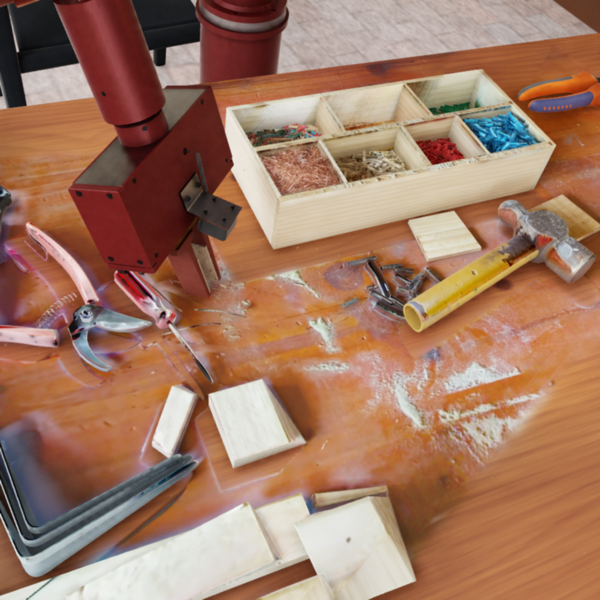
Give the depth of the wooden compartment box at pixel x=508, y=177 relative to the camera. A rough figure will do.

74 centimeters.

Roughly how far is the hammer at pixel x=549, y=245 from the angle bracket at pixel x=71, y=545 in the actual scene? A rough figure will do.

50 centimeters.

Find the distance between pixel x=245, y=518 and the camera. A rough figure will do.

47 centimeters.

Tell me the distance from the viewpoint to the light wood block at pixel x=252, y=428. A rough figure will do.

53 centimeters.

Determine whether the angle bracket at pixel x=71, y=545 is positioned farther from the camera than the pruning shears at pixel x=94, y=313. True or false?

False.

